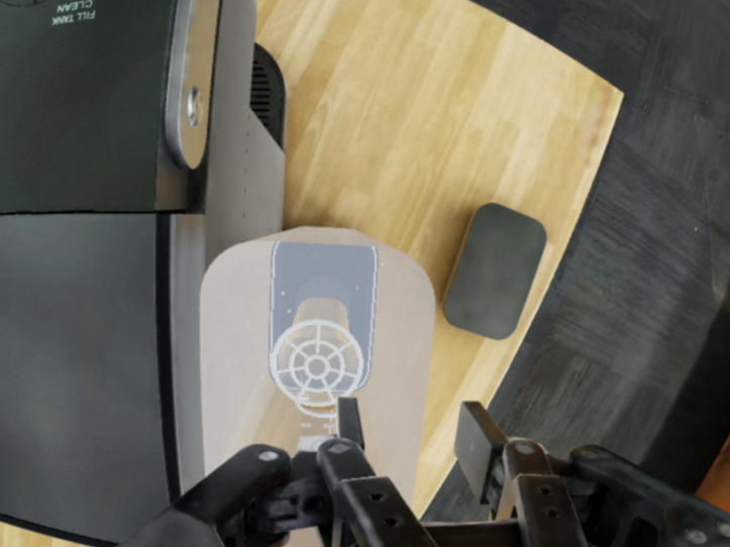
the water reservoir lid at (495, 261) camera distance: 42.2 cm
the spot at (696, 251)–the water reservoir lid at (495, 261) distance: 125.6 cm
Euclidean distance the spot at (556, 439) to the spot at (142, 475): 139.4 cm
